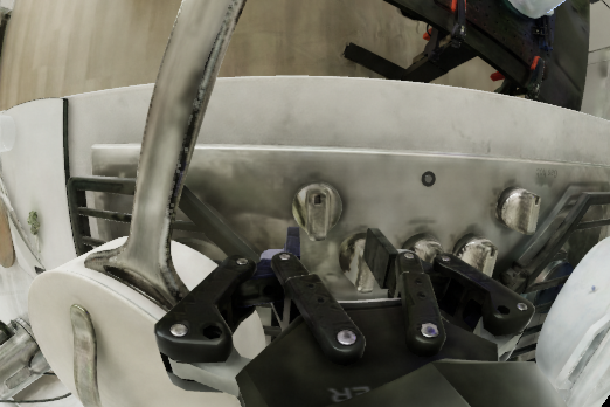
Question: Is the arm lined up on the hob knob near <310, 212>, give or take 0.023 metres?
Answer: yes

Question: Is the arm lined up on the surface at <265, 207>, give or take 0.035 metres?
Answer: no

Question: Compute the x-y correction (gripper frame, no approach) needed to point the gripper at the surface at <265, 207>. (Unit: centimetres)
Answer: 4.8 centimetres left, then 1.2 centimetres down

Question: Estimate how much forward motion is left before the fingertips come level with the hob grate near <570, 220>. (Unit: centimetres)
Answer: 2.2 centimetres

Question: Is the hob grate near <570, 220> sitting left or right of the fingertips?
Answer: right

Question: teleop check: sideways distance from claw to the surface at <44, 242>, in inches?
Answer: 15.9 inches left

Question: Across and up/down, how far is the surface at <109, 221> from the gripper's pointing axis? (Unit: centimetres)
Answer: 24.4 centimetres left, then 4.5 centimetres down

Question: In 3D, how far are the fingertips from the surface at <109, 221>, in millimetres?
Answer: 272 millimetres

